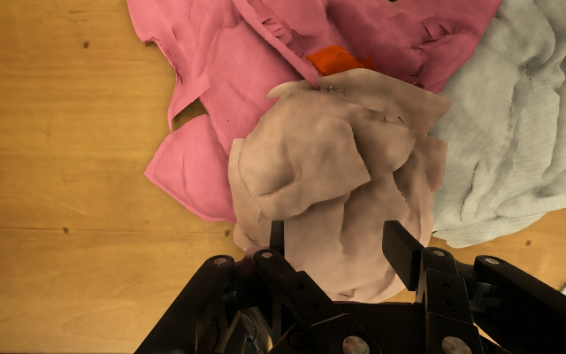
From where this photo was taken, how far away is the point at (217, 158)? Answer in a sentence. Answer: As far as I can tell, the point at (217, 158) is 220 millimetres from the camera.
From the point at (217, 158), how far is the point at (211, 134)? Answer in a sentence. Answer: In the real scene, the point at (217, 158) and the point at (211, 134) are separated by 19 millimetres, point to point.
How far does the point at (348, 194) sit from the point at (85, 49)? Answer in a sentence. Answer: In the real scene, the point at (85, 49) and the point at (348, 194) are separated by 238 millimetres, point to point.
Tell me the distance between the camera and the point at (329, 157). Answer in a sentence. Answer: The estimated depth of the point at (329, 157) from the camera is 169 millimetres.
